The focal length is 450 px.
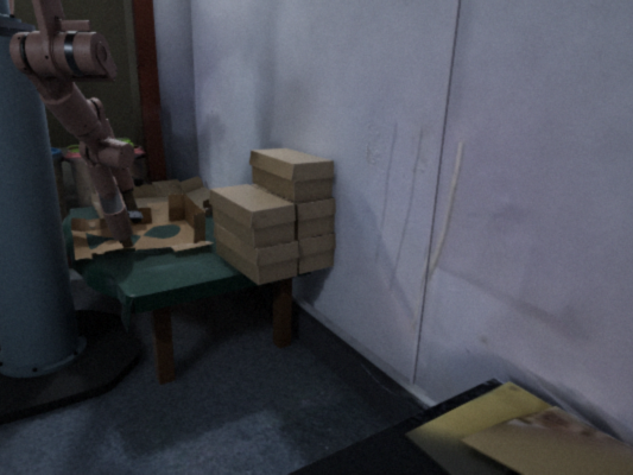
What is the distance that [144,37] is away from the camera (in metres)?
1.674

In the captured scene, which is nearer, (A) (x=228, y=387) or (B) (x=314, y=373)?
(A) (x=228, y=387)

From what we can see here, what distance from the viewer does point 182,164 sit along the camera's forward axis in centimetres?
192.0

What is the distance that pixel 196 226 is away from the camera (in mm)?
1274

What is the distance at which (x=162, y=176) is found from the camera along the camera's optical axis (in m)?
1.854

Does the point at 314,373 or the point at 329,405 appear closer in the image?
the point at 329,405

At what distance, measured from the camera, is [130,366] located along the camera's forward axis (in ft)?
3.814

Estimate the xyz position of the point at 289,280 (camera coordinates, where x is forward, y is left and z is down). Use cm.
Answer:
(125.5, 7.7, 12.0)

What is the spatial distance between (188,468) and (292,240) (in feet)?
1.729

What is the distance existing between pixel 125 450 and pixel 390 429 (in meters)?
0.590

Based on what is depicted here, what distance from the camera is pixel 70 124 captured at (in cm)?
85.9

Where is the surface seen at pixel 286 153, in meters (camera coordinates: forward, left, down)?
(1.188, 0.079, -0.219)

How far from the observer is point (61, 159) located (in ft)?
5.596

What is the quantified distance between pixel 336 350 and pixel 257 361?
22.8 centimetres

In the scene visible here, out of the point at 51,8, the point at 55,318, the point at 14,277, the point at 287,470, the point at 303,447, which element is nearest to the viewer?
the point at 51,8

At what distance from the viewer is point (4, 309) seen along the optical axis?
41.20 inches

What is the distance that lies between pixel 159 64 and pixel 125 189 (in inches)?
27.24

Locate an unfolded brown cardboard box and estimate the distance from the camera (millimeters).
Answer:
(178, 206), 1493 millimeters
